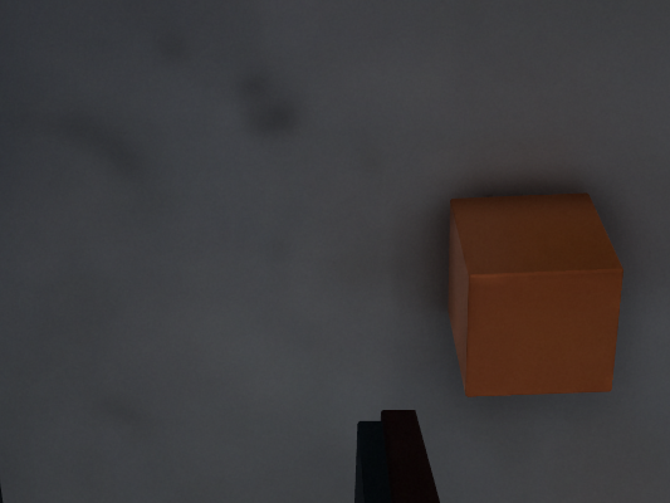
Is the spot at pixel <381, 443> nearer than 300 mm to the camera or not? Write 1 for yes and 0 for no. 1
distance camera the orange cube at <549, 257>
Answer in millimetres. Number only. 225
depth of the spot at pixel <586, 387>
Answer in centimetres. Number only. 23.4
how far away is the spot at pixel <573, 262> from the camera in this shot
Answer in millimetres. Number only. 224
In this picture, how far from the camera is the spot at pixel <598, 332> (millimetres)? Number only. 228
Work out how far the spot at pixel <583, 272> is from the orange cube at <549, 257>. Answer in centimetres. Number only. 0.7
